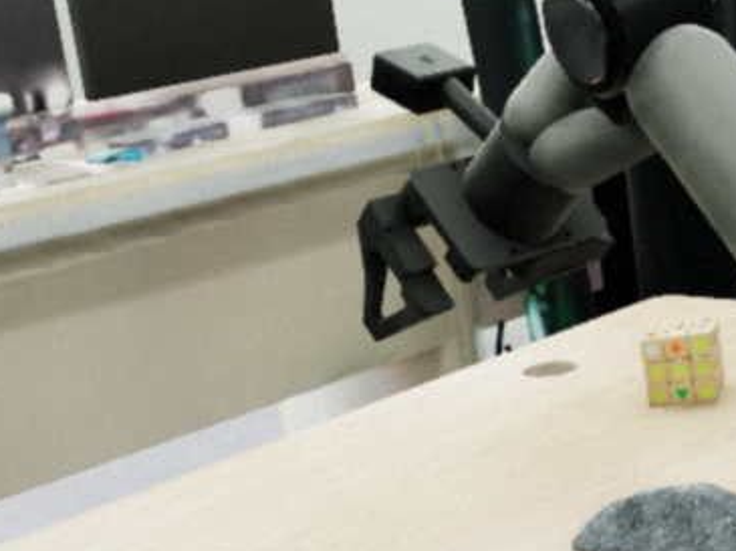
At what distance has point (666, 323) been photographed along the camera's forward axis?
1.409 metres

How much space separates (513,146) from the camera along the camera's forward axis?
2.871ft

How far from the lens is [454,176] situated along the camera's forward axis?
91.3 cm

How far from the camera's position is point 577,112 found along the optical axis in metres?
0.869

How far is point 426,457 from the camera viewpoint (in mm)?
1349

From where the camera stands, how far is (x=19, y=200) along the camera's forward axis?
2626 mm

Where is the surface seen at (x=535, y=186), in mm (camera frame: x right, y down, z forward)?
(83, -44, 870)

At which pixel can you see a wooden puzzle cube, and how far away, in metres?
(678, 380), 1.369 metres

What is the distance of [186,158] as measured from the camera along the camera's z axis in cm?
285.0

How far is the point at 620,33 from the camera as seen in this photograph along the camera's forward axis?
0.773m

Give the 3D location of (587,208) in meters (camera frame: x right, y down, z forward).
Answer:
(0.119, -0.036, 0.938)
